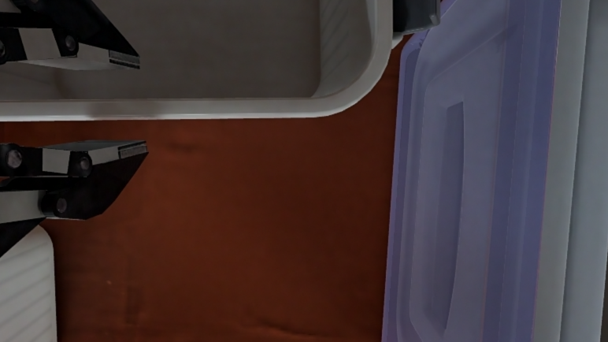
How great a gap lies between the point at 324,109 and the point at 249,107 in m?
0.033

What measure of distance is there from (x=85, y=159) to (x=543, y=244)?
0.155 m

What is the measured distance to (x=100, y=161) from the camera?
0.415 feet

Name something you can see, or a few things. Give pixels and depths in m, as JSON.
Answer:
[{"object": "translucent purple bin", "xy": [457, 328], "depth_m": 0.166}]

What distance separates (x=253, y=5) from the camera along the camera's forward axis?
0.281 m

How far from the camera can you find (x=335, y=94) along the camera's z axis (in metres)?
0.161

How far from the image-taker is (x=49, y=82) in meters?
0.266

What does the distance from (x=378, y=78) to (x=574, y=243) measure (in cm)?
9.7

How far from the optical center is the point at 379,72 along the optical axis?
16.1 centimetres

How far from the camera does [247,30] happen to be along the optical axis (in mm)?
282

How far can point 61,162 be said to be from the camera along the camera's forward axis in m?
0.108

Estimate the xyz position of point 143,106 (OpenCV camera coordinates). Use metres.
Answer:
(-0.069, -0.028, 0.156)

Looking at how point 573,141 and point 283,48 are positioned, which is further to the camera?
point 283,48

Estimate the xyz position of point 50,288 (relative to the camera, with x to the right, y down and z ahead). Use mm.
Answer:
(-189, 88, 270)

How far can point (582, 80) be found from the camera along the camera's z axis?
121mm

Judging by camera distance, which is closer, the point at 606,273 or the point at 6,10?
the point at 6,10

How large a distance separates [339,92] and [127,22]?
0.205 metres

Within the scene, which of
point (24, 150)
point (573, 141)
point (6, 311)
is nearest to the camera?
point (24, 150)
